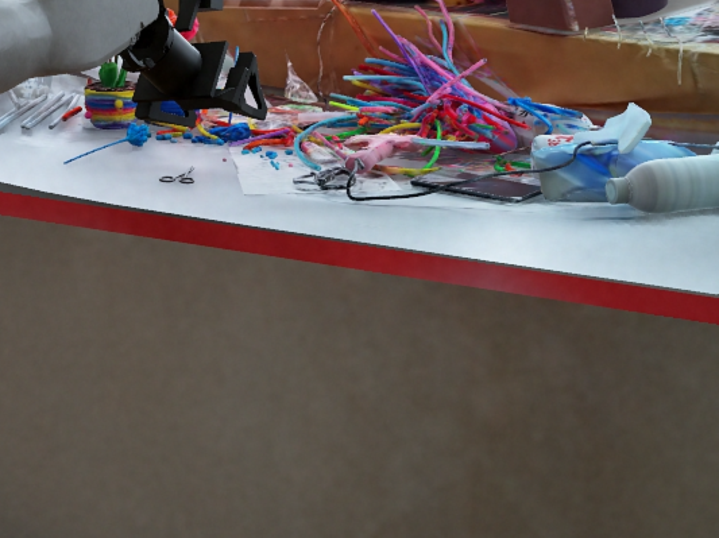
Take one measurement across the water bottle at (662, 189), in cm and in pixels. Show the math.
Physical span ≈ 6.0 cm
Endpoints: (660, 159), (665, 212)
Span in the image = √((665 - 660)² + (212 - 159)²) = 53 px
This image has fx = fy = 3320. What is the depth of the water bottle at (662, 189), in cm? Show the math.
Depth = focal length × physical span / span in the image = 3320 × 6.0 / 53 = 375.8 cm
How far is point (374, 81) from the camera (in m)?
4.22
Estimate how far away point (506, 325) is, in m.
4.31
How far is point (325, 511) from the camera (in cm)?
456.3
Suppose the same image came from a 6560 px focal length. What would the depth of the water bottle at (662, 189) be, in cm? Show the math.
Depth = focal length × physical span / span in the image = 6560 × 6.0 / 53 = 742.6 cm
